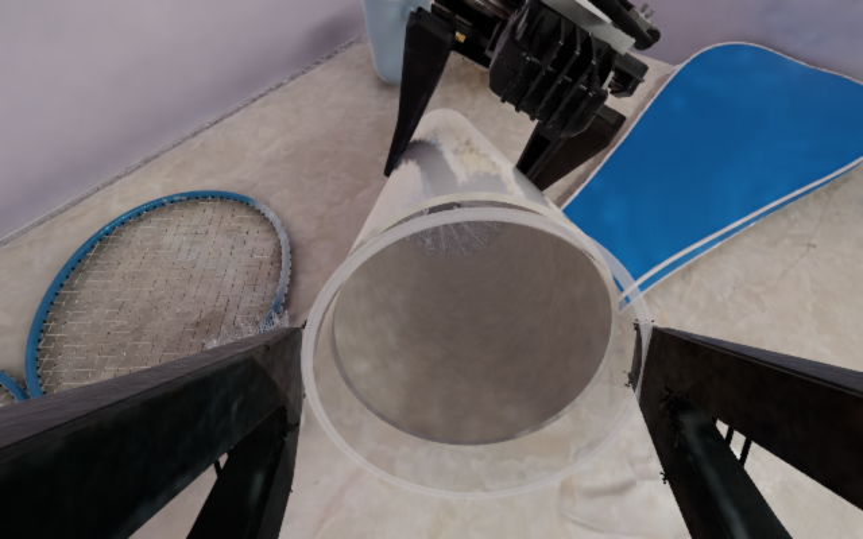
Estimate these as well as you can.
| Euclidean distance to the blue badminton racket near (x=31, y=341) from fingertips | 41.0 cm. |
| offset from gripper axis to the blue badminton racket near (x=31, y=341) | Left: 32.1 cm / down: 13.5 cm. |
